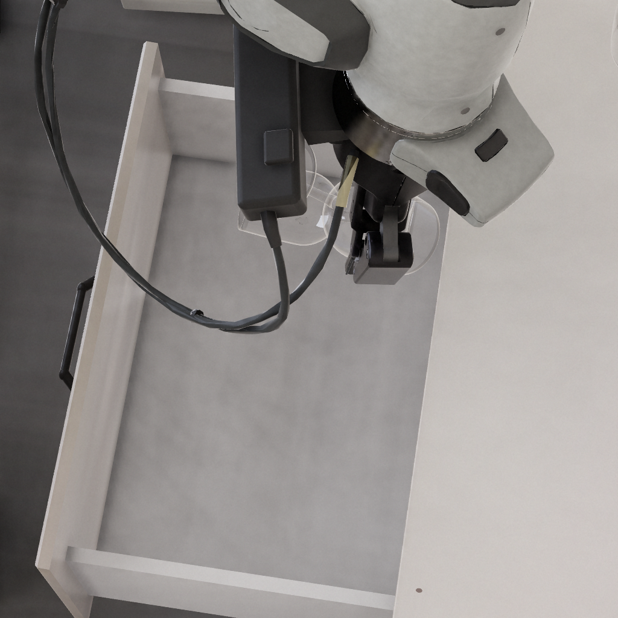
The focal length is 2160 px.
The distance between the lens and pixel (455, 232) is 1.47 m.
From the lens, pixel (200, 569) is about 1.46 m away.
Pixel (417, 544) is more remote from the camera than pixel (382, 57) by 0.27 m.
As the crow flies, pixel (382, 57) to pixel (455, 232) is 0.35 m.
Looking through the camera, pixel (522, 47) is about 1.51 m away.
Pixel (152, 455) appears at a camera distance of 1.62 m.
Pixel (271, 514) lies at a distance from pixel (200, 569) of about 0.15 m.
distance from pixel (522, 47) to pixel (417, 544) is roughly 0.36 m
